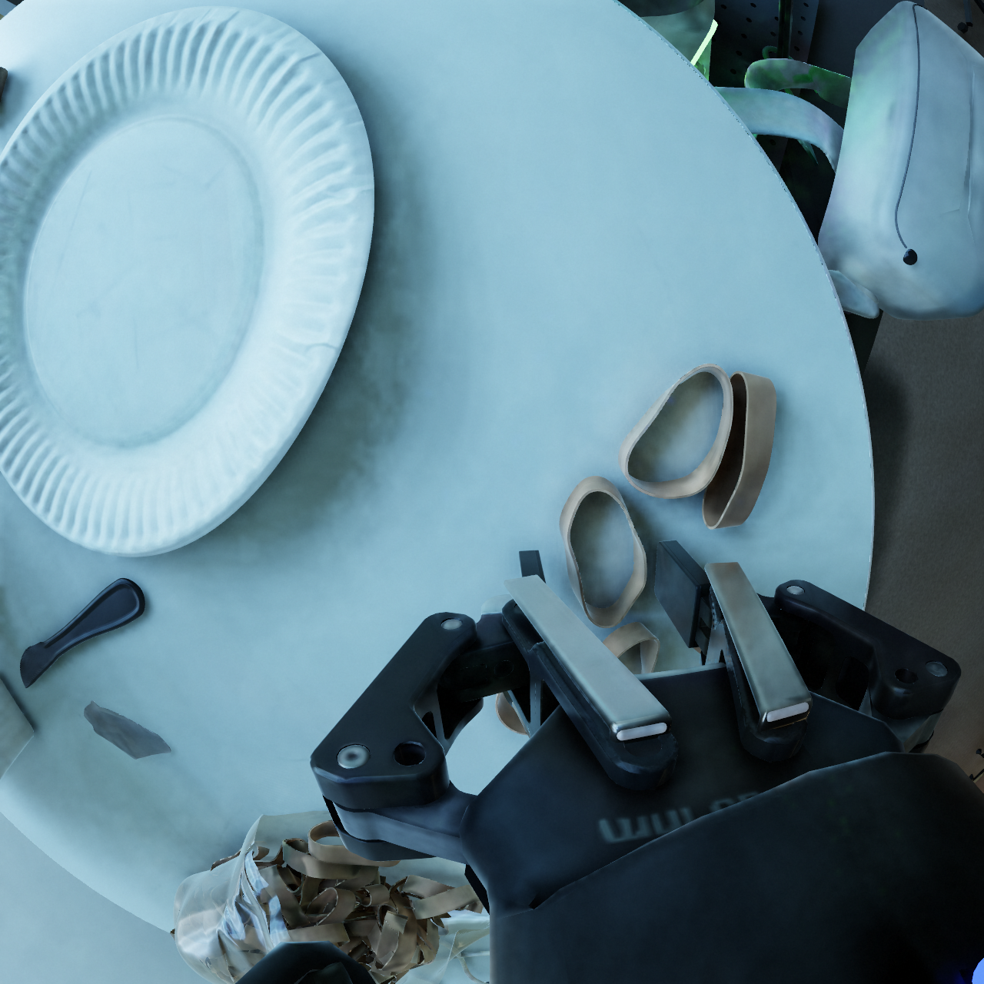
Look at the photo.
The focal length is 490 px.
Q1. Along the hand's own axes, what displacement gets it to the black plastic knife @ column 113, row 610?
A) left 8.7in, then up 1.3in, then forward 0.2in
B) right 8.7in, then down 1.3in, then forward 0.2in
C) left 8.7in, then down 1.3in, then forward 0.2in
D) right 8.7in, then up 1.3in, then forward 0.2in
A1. C)

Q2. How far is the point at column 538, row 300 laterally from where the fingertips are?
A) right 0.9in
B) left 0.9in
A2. B)

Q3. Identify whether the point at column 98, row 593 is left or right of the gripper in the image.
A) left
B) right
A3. A)

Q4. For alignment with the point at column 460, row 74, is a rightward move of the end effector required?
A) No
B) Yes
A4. A)

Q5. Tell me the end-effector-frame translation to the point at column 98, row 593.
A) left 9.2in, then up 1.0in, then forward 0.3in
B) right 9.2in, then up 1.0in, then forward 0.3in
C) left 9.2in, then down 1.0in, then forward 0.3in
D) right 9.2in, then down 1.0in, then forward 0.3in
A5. C)

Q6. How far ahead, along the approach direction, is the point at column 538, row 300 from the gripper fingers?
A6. 0.3in

